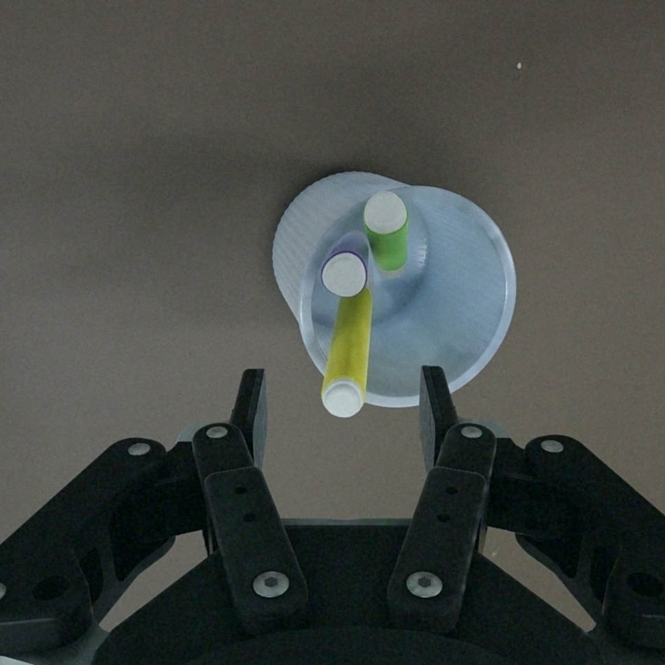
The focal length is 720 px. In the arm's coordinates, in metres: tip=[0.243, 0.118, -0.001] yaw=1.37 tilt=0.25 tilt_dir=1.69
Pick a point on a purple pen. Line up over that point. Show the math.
Purple pen: pixel (340, 279)
Spot straight below the gripper: (301, 324)
Error right in the image ≈ 0.005 m
Error up in the image ≈ 0.029 m
Image right, in the arm's axes = (cos(yaw), sin(yaw)) = (cos(1.37), sin(1.37)) = (0.199, 0.980)
Image up, in the arm's axes = (-sin(yaw), cos(yaw)) = (-0.980, 0.199)
Move = error right × image right + error up × image up = 0.005 × (0.199, 0.980) + 0.029 × (-0.980, 0.199) = (-0.027, 0.011) m
Goal = tip + move = (0.243, 0.118) + (-0.027, 0.011) = (0.216, 0.129) m
Distance to move = √((-0.027)² + 0.011²) = 0.029 m
Lined up already (within 0.02 m)? 0.029 ≥ 0.02, so no
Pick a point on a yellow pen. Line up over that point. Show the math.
Yellow pen: pixel (340, 366)
Spot straight below the gripper: (301, 324)
Error right in the image ≈ 0.010 m
Error up in the image ≈ -0.007 m
Image right, in the arm's axes = (cos(yaw), sin(yaw)) = (cos(1.37), sin(1.37)) = (0.199, 0.980)
Image up, in the arm's axes = (-sin(yaw), cos(yaw)) = (-0.980, 0.199)
Move = error right × image right + error up × image up = 0.010 × (0.199, 0.980) + (-0.007) × (-0.980, 0.199) = (0.009, 0.008) m
Goal = tip + move = (0.243, 0.118) + (0.009, 0.008) = (0.252, 0.126) m
Distance to move = √(0.009² + 0.008²) = 0.012 m
Lined up already (within 0.02 m)? 0.012 < 0.02, so yes
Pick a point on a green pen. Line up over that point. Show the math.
Green pen: pixel (380, 208)
Spot straight below the gripper: (301, 324)
Error right in the image ≈ 0.022 m
Error up in the image ≈ 0.049 m
Image right, in the arm's axes = (cos(yaw), sin(yaw)) = (cos(1.37), sin(1.37)) = (0.199, 0.980)
Image up, in the arm's axes = (-sin(yaw), cos(yaw)) = (-0.980, 0.199)
Move = error right × image right + error up × image up = 0.022 × (0.199, 0.980) + 0.049 × (-0.980, 0.199) = (-0.044, 0.031) m
Goal = tip + move = (0.243, 0.118) + (-0.044, 0.031) = (0.199, 0.149) m
Distance to move = √((-0.044)² + 0.031²) = 0.054 m
Lined up already (within 0.02 m)? 0.054 ≥ 0.02, so no
